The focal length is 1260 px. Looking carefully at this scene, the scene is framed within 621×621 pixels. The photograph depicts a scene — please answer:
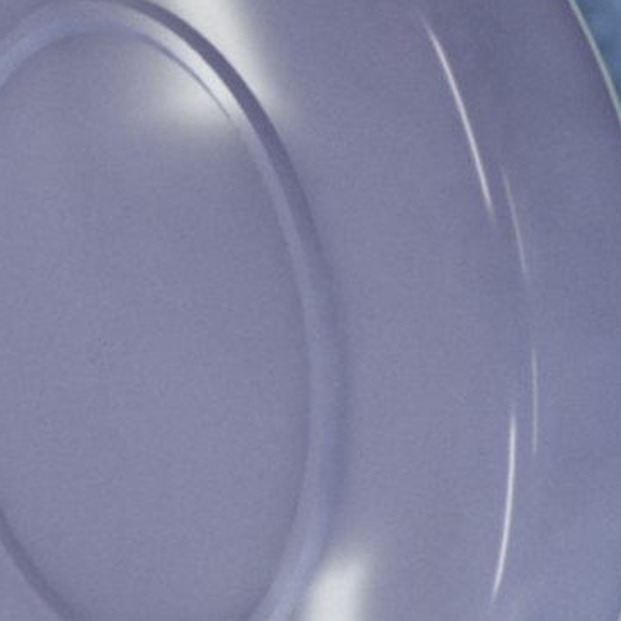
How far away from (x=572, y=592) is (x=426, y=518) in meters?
0.020

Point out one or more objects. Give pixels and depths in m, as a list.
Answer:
- plate [417,368]: 0.155 m

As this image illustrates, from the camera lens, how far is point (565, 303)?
14.7 centimetres

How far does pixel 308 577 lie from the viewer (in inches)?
6.82

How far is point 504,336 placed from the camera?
0.146 metres

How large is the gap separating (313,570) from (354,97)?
64 mm

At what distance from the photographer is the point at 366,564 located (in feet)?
0.541

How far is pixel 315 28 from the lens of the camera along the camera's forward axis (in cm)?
16.1

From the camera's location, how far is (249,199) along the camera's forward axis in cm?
17.4

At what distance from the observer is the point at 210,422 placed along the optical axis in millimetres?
186

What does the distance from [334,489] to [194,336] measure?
0.034 metres

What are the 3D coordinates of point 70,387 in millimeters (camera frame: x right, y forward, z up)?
(-41, 212, -13)

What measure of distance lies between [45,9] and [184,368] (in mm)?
62

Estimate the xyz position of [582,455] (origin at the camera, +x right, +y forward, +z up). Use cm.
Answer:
(3.2, 15.0, -1.7)

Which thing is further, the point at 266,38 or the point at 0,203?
the point at 0,203

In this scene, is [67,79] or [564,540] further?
[67,79]

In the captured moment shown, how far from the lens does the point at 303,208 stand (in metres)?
0.165

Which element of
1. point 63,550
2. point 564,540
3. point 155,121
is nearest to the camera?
point 564,540
